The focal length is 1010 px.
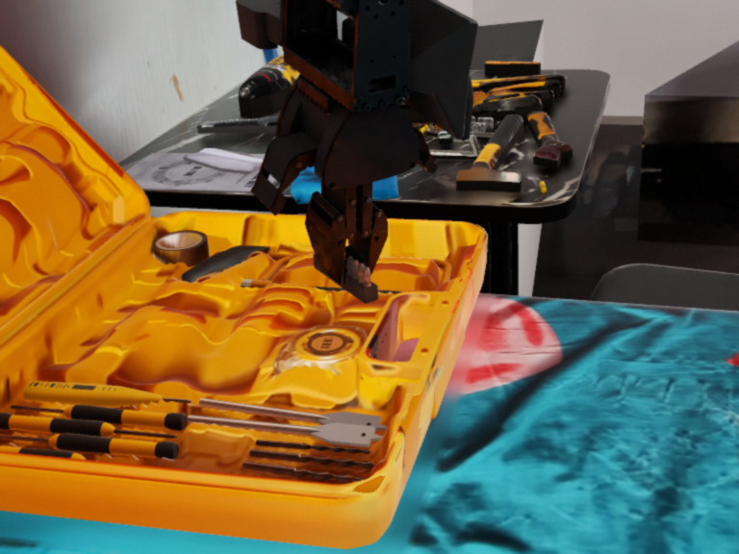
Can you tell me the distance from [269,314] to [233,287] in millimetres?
69

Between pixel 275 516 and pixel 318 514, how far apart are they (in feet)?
0.080

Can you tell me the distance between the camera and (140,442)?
0.607 m

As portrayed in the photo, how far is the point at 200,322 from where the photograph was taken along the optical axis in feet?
2.443

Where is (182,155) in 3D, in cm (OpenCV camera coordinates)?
(-21.4, -13.9, 116.1)

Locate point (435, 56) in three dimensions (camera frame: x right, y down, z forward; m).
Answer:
(0.043, -0.143, 0.656)

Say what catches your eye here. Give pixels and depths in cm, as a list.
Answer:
- hammer (484, 165): 101.1 cm
- small precision driver (40, 422): 63.6 cm
- adjustable wrench (549, 140): 108.9 cm

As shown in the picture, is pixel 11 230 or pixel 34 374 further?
pixel 11 230

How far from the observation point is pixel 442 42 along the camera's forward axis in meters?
0.654

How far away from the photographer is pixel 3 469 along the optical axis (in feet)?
1.814

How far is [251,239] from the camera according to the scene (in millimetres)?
868

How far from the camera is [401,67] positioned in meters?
0.641

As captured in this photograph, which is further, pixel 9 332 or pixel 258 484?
pixel 9 332

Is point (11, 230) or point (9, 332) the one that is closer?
point (9, 332)

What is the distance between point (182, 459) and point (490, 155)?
21.76 inches

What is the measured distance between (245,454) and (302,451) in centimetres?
3.3

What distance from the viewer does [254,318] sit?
2.409ft

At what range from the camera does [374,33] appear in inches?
24.32
